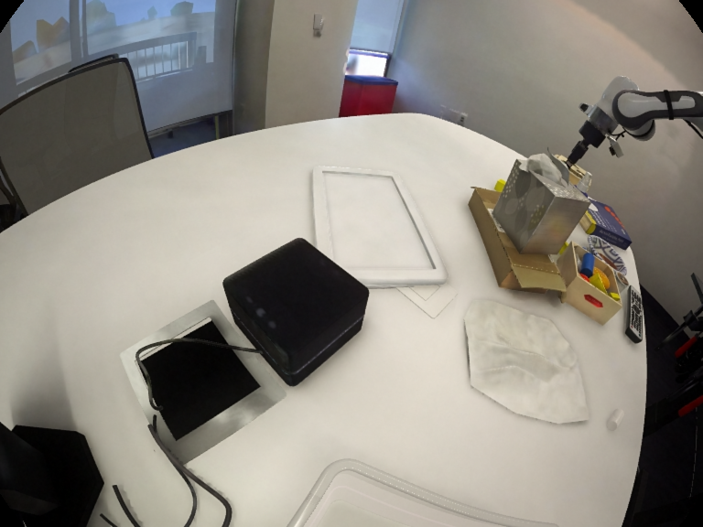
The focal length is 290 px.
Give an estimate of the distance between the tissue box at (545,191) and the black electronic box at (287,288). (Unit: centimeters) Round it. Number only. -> 39
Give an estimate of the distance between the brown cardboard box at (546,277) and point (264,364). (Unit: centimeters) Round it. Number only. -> 45
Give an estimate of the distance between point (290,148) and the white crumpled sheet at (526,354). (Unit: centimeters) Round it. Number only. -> 67
